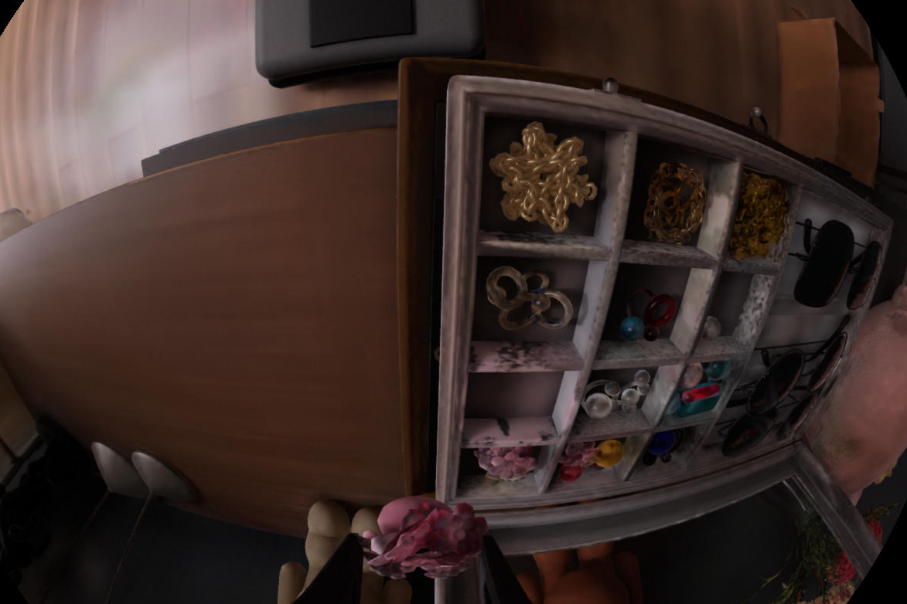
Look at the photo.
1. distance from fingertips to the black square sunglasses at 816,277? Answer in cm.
roughly 22.4 cm
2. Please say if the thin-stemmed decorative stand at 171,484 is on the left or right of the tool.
Easy: left.
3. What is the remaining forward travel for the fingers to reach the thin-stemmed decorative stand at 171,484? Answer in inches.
Roughly 5.2 in.
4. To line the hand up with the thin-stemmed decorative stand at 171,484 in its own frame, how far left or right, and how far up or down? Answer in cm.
It's 29.9 cm to the left and 18.3 cm down.
